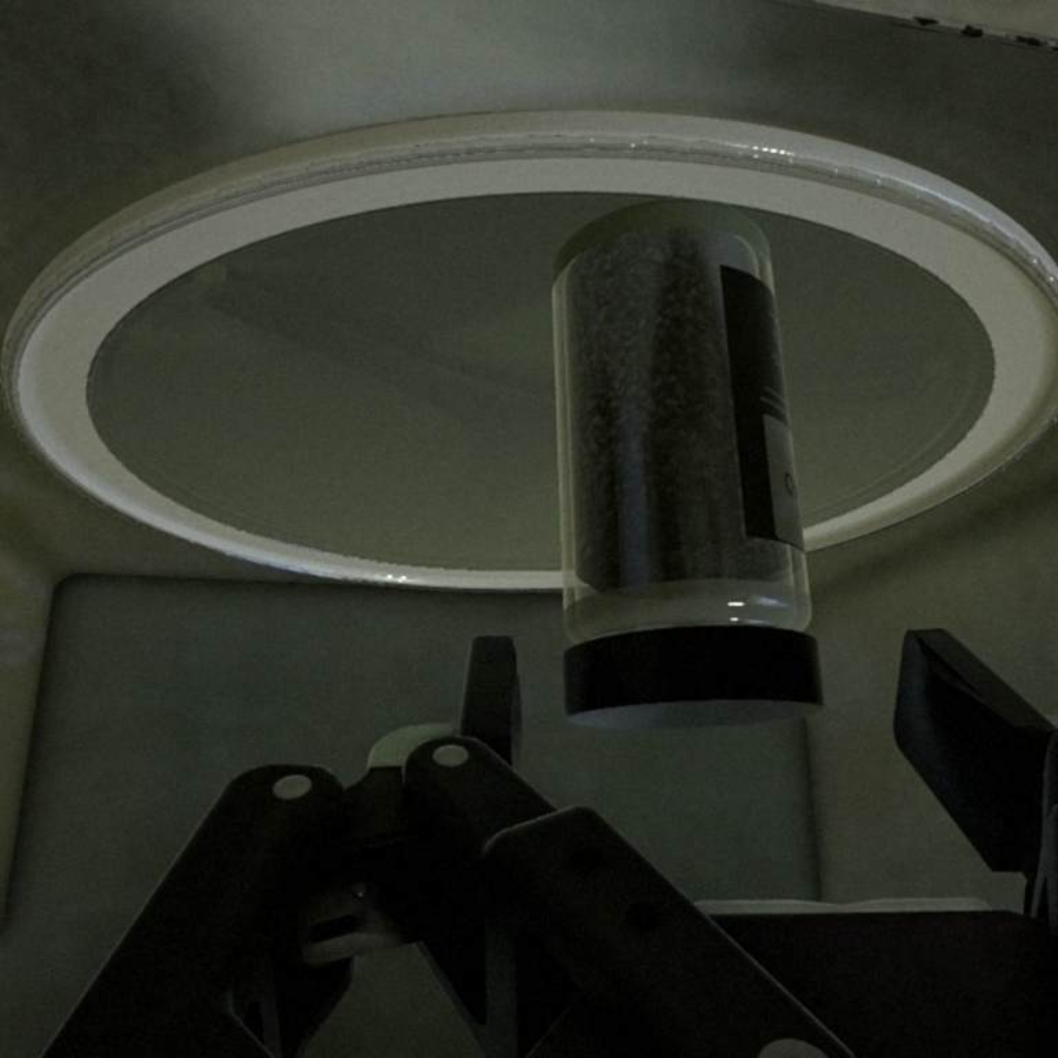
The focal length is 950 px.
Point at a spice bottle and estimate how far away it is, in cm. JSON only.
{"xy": [652, 471], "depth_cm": 15.7}
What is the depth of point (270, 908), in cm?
9.2
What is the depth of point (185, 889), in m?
0.09
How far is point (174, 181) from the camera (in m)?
0.17
